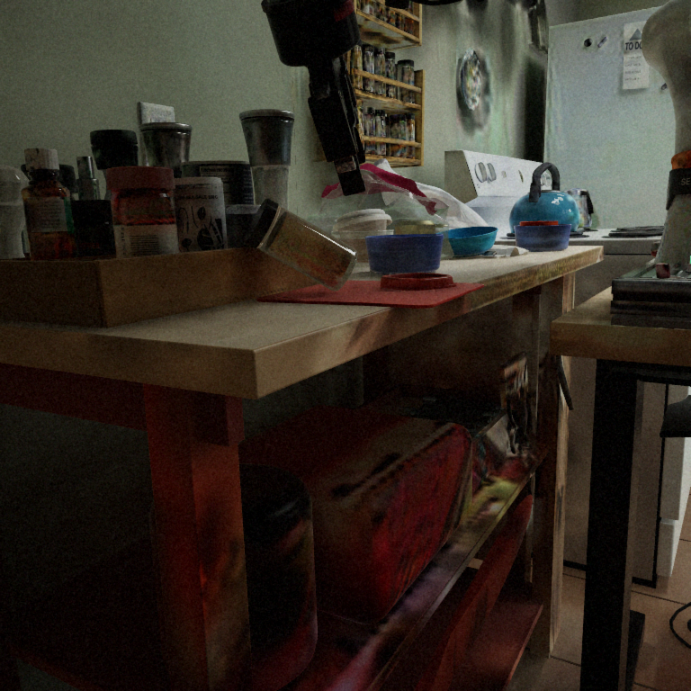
the spice jar at (321, 260) real width: 0.047 meters
the spice jar at (321, 260) end-to-end length: 0.090 meters
larger camera distance the tall flared container at (265, 174) or the spice jar at (321, 260): the tall flared container
less depth (the small red lid at (411, 281) vs the blue cup at (533, 241)): the small red lid
